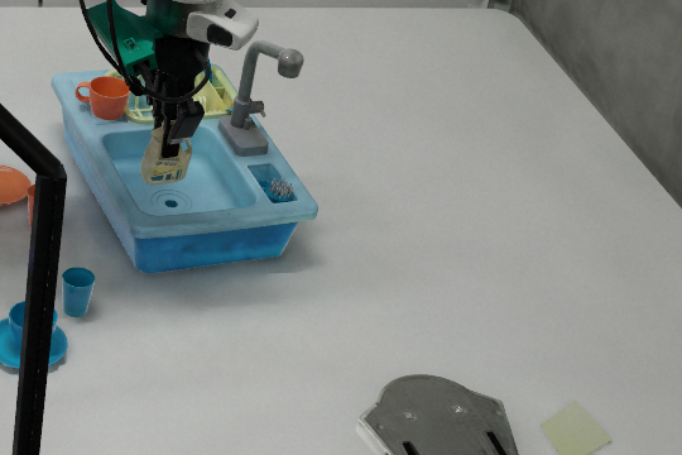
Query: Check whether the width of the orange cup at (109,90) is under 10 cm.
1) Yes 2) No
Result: 1
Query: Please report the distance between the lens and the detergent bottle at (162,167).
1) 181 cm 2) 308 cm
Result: 1
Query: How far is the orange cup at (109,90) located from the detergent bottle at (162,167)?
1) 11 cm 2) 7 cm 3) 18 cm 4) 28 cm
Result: 4
